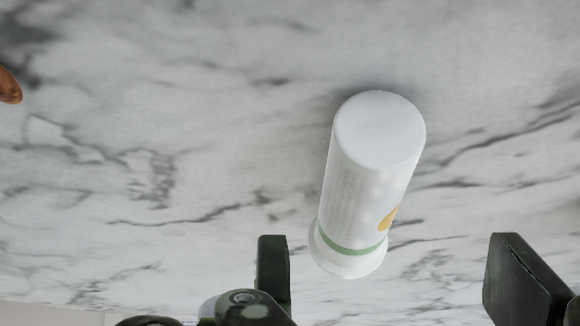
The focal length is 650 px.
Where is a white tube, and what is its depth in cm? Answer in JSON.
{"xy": [380, 149], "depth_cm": 19.4}
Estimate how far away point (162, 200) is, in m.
0.274
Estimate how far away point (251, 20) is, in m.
0.172
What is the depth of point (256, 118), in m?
0.217
